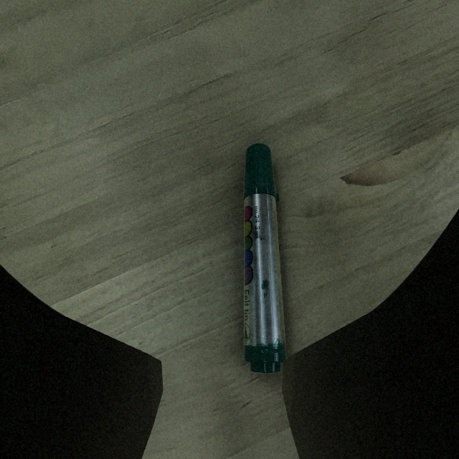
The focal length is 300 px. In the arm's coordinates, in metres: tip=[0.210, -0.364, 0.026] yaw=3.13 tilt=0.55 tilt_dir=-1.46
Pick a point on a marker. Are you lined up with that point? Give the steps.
Marker: at (267, 310)
Spot straight below the gripper: (232, 358)
Offset right in the picture ≈ 0.017 m
Offset up in the picture ≈ 0.022 m
Picture right, in the arm's axes = (cos(yaw), sin(yaw)) = (cos(3.13), sin(3.13)) = (-1.000, 0.012)
Picture up, in the arm's axes = (-sin(yaw), cos(yaw)) = (-0.012, -1.000)
Move = offset right · picture right + offset up · picture up = 0.017 · (-1.000, 0.012) + 0.022 · (-0.012, -1.000) = (-0.017, -0.022) m
Target = tip + move = (0.210, -0.364) + (-0.017, -0.022) = (0.193, -0.386) m
Length of the move = √((-0.017)² + (-0.022)²) = 0.028 m
Lined up (within 0.02 m)? 0.028 ≥ 0.02, so no
